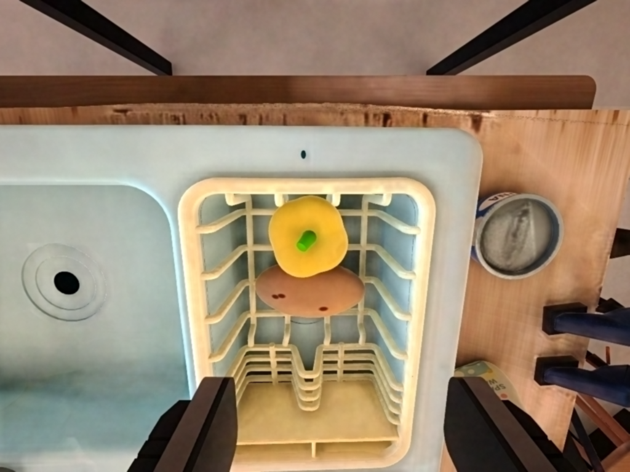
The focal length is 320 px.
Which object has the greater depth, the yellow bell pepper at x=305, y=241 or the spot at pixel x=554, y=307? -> The spot at pixel x=554, y=307
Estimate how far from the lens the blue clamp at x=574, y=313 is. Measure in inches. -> 10.4 inches
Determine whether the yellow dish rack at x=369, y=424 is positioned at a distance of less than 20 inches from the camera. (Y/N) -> Y
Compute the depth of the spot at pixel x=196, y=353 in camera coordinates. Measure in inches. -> 7.1 inches
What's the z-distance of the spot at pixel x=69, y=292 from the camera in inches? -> 10.3 inches
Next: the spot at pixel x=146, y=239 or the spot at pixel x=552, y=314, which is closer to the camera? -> The spot at pixel x=146, y=239
